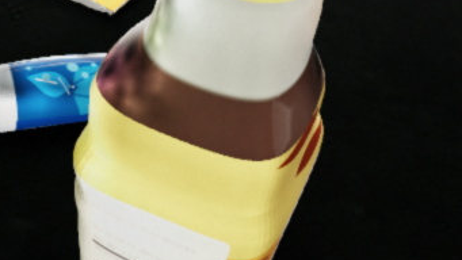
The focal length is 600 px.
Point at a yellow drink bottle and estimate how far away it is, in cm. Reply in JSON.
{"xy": [195, 137], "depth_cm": 13.0}
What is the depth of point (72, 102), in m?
0.298
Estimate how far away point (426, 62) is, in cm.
41.2
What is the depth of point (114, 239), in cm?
16.3
